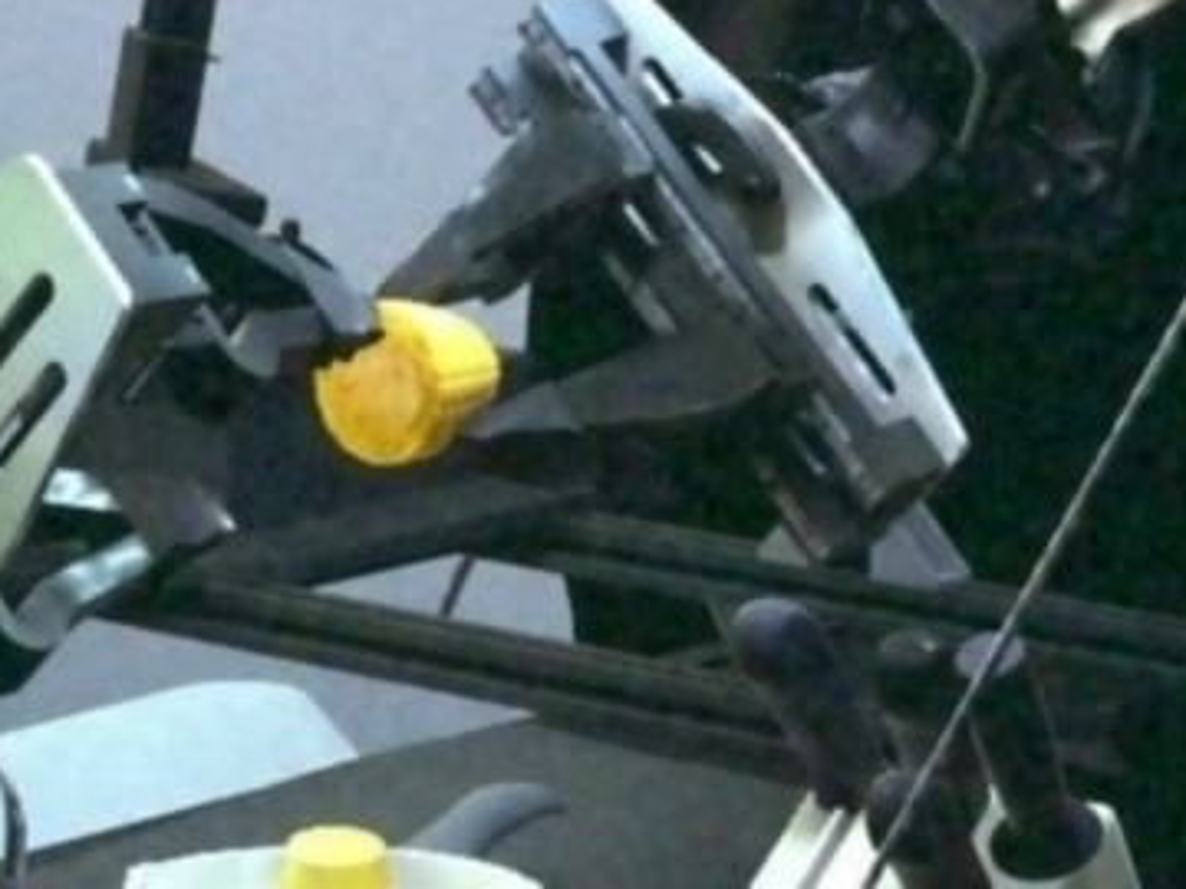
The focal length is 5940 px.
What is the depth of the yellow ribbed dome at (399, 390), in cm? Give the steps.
Real size ≈ 4.1 cm
Edge pixels: (342, 447), (467, 323)
Size in pixels = √((467 - 342)² + (447 - 323)²) = 176 px
Depth = focal length · real size / size in pixels = 5940 · 4.1 / 176 = 138.4 cm
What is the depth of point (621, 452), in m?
1.399
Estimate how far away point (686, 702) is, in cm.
185.2
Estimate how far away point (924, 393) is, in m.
1.412
